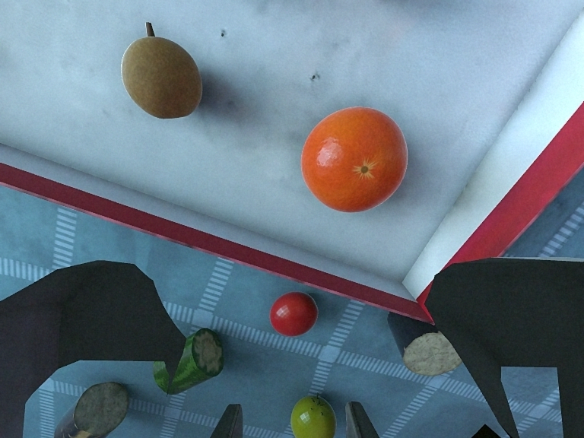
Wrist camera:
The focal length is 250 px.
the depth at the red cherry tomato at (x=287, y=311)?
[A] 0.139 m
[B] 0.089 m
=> A
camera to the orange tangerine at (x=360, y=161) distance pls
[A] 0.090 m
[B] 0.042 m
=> A
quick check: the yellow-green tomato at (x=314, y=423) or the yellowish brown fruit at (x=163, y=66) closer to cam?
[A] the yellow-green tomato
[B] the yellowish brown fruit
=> B
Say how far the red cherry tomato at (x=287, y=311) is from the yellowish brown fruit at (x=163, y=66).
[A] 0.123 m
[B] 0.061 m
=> A
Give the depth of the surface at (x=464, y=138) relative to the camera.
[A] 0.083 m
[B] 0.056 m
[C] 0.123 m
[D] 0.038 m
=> C
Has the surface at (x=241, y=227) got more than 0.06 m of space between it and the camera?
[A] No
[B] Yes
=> B
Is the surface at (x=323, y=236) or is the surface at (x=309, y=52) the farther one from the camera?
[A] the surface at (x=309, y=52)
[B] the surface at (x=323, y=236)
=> B
